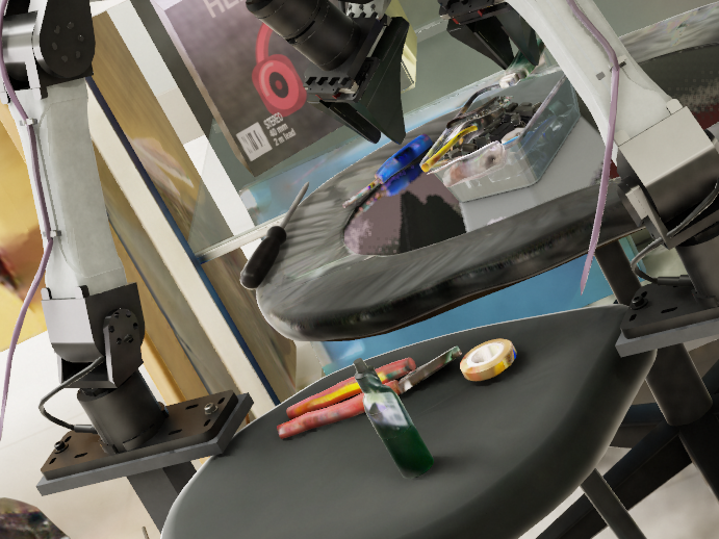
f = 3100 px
Estimate how far from the lens the beige tape roll at column 488, row 356 is. In metres, please.
2.72m
Please determine how far apart the clear plastic container at column 483, row 164 and the black handled screwdriver at column 253, row 275 are. In metres, please.
0.27m
Tell me the distance from the camera to the clear plastic container at column 483, row 164. In metres, please.
2.87m
Estimate the camera's range to pixel column 628, row 129. In metres, please.
2.52m
Compute the depth of the black handled screwdriver at column 253, row 275 in camera coordinates. In metres, please.
3.00m
How far does the camera sit from pixel column 334, row 494? In metres, please.
2.64m
Pixel column 619, row 403 and pixel column 704, row 414: which is further from the camera?
pixel column 704, row 414
